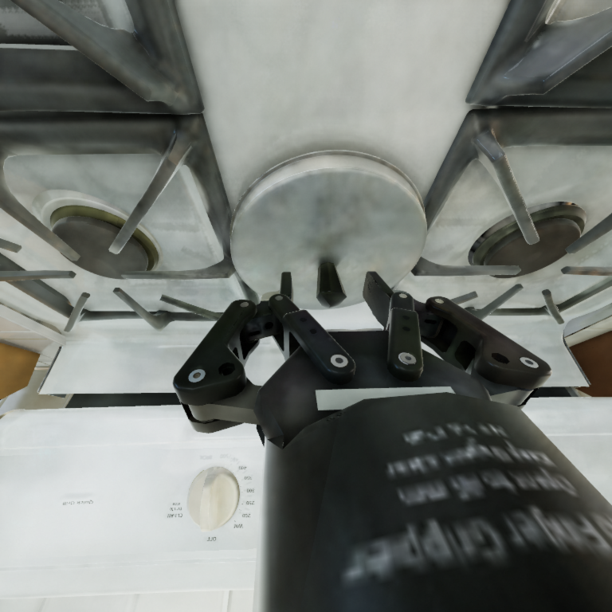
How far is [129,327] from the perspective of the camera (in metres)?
0.33

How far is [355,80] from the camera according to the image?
11.2 cm

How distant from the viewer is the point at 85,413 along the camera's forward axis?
25.3 centimetres

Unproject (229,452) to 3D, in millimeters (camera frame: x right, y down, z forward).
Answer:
(-84, 159, 242)

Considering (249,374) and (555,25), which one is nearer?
(555,25)

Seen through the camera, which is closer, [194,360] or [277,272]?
[194,360]

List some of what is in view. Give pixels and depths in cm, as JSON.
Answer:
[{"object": "burner grate", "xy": [27, 72], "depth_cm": 10.6}]

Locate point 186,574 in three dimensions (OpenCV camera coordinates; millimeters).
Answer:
(-115, 258, 213)

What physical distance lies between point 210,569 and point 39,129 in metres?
0.37

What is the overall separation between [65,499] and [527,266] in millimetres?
533

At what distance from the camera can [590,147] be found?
0.498ft

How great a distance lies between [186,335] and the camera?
338mm

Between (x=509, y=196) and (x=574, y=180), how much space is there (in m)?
0.09

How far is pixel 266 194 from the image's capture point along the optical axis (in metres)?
0.13

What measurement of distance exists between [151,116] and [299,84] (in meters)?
0.08

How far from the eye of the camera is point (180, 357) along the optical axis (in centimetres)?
32.9

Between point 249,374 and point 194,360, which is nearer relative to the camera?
point 194,360

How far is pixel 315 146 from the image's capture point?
0.14 m
